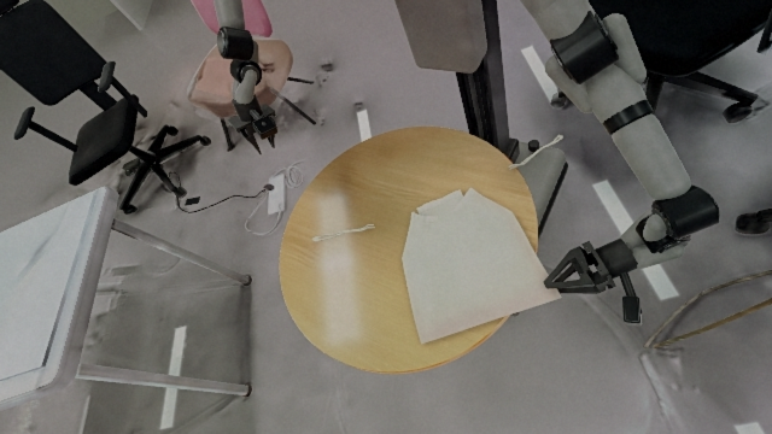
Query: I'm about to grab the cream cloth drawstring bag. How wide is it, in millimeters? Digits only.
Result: 257
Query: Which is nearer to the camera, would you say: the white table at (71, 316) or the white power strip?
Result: white table
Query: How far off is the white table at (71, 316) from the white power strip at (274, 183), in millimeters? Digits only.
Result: 1214
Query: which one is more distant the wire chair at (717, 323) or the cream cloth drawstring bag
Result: wire chair
